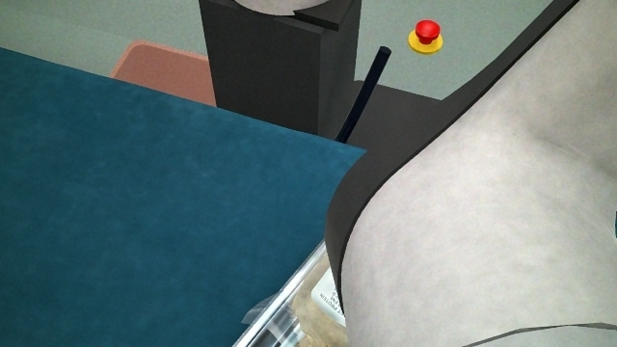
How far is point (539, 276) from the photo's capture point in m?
0.174

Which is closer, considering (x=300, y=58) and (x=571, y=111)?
(x=571, y=111)

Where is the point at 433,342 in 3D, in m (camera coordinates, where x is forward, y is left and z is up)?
(0.171, -0.033, -0.044)

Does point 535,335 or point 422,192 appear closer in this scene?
point 535,335

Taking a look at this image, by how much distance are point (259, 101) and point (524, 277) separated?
0.647 metres

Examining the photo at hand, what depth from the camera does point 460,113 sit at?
217 millimetres

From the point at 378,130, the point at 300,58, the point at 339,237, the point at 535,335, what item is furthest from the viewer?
the point at 378,130

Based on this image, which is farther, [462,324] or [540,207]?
[540,207]

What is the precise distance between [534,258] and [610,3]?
0.072 metres

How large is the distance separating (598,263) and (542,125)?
4.4 cm

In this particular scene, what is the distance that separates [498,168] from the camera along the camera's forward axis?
0.668 feet

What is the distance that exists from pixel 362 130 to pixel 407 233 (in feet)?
3.817

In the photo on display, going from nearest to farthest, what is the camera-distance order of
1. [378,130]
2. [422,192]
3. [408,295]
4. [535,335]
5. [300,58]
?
1. [535,335]
2. [408,295]
3. [422,192]
4. [300,58]
5. [378,130]

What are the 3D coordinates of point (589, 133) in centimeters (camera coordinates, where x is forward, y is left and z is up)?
(20.0, -8.6, 1.2)

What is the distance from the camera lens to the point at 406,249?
197 millimetres

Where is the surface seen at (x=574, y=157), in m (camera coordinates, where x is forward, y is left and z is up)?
(0.207, -0.084, 0.005)

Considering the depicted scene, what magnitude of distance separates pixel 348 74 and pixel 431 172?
67.0 cm

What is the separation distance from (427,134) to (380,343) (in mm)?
73

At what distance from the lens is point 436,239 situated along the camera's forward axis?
0.192 m

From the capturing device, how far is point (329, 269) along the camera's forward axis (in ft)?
1.429

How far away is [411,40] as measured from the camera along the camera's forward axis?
115.2 cm

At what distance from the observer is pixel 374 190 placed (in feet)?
0.730

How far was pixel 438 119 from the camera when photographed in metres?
0.223
